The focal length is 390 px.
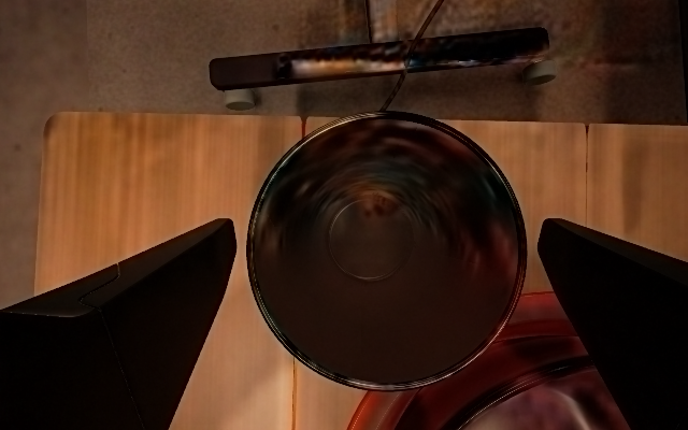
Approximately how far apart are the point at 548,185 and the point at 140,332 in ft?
0.65

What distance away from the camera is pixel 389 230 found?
200mm

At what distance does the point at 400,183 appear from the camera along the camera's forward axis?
16.7 centimetres

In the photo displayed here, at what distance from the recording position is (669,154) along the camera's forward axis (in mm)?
201

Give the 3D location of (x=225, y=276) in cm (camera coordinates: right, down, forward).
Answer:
(-3.1, 1.6, 10.2)

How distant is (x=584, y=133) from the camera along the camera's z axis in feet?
0.66

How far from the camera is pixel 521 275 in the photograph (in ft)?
0.33

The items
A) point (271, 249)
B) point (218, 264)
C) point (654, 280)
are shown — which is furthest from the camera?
point (271, 249)

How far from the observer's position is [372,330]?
0.14m

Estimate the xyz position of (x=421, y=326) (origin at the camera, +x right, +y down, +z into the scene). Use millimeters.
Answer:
(27, 38, 133)

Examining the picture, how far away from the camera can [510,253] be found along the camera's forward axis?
0.11 m

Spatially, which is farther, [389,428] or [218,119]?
[218,119]

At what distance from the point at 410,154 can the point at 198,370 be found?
15.9 centimetres

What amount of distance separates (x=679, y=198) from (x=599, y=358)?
0.17m

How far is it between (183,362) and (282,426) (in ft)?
0.46

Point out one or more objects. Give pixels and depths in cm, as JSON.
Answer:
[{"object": "dark brown cup", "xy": [414, 244], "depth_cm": 19.5}]

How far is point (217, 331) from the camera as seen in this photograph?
0.665ft

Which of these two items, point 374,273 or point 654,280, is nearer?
point 654,280
